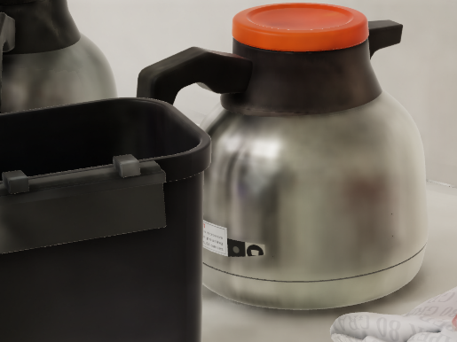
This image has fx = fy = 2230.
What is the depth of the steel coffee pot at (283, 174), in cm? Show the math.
Physical size ~ 17.2 cm
Opposite edges: (267, 49), (311, 309)
Size in pixels = sqrt((311 - 267)**2 + (309 - 49)**2) = 264 px
Distance from the camera = focal length * physical size / size in pixels = 2230 * 17.2 / 264 = 145.3 cm
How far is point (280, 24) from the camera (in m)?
1.470
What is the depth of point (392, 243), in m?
1.466
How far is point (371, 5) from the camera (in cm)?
170.2
